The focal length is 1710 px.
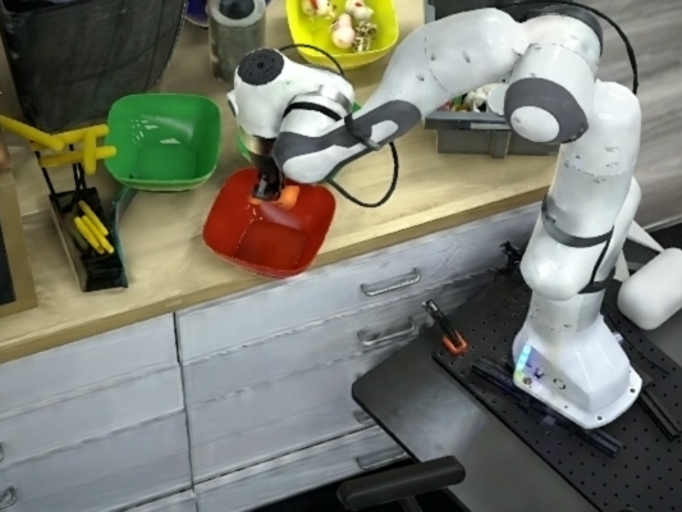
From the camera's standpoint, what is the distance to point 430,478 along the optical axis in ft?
7.459

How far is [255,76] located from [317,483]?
3.962 ft

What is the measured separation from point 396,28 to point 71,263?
0.740m

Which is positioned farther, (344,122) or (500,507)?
(500,507)

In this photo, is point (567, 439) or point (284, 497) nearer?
point (567, 439)

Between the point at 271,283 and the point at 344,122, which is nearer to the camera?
the point at 344,122

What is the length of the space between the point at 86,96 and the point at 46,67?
125 millimetres

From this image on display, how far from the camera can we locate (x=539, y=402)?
2.822 meters

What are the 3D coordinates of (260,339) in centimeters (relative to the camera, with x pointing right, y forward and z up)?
(-14.2, 302.1, -14.8)

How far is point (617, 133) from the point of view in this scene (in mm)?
2358

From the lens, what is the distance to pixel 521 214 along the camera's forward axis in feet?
9.929

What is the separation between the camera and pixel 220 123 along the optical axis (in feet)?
9.704

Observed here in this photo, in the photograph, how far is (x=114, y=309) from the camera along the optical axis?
2.821 metres

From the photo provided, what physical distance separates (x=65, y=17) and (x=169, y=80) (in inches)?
13.44

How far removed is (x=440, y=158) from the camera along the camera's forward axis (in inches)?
119.38

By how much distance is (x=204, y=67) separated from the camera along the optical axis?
315.0cm

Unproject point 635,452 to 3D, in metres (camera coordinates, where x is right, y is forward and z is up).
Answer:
(0.481, 2.794, -0.321)
